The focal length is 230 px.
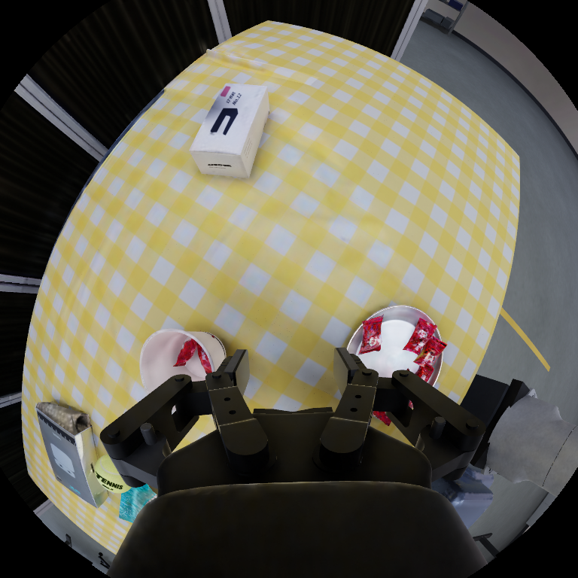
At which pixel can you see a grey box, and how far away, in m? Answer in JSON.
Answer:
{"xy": [68, 431], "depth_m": 0.193}

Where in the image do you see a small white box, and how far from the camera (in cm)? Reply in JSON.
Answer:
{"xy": [223, 131], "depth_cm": 22.0}

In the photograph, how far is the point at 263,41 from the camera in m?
0.30

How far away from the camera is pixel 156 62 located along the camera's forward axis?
1.148ft

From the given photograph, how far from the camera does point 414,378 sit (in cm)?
9.6

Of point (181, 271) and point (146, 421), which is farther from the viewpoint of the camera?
point (181, 271)

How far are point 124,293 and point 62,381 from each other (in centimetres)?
22.9

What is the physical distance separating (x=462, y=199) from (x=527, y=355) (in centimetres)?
173.6

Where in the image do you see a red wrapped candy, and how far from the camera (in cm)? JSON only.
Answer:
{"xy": [370, 343], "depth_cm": 24.6}

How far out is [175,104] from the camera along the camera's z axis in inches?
11.01

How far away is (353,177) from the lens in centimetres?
27.5

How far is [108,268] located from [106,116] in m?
0.56

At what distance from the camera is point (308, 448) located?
0.197 feet

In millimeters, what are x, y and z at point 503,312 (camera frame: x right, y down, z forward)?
(1343, 148, 1020)

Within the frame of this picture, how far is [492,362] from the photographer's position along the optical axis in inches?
39.28

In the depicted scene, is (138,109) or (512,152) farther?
(138,109)

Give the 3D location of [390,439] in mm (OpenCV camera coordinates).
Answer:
(33, 49, 60)

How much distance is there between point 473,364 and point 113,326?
0.52m

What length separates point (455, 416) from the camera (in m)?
0.06
